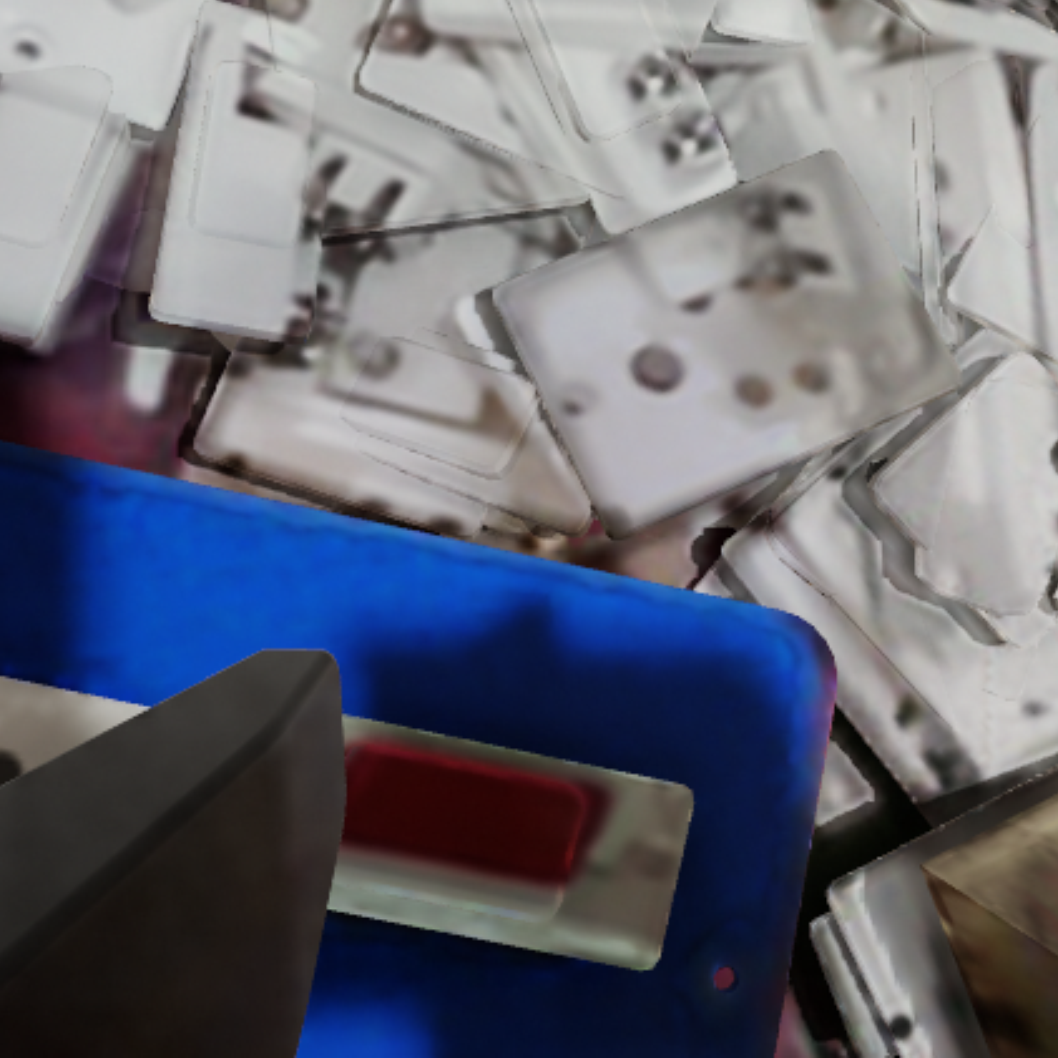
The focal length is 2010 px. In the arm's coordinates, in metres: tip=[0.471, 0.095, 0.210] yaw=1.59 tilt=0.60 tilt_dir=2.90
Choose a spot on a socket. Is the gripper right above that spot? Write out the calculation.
Socket: at (647, 405)
Spot straight below the gripper: (591, 828)
Gap right in the picture ≈ 0.008 m
Gap up in the picture ≈ 0.060 m
Picture right, in the arm's axes = (cos(yaw), sin(yaw)) = (cos(1.59), sin(1.59)) = (-0.019, 1.000)
Picture up, in the arm's axes = (-sin(yaw), cos(yaw)) = (-1.000, -0.019)
Move = gap right × picture right + gap up × picture up = 0.008 × (-0.019, 1.000) + 0.060 × (-1.000, -0.019) = (-0.060, 0.007) m
Target = tip + move = (0.471, 0.095) + (-0.060, 0.007) = (0.411, 0.102) m
Length of the move = √((-0.060)² + 0.007²) = 0.060 m
Lined up (within 0.02 m)? 0.060 ≥ 0.02, so no
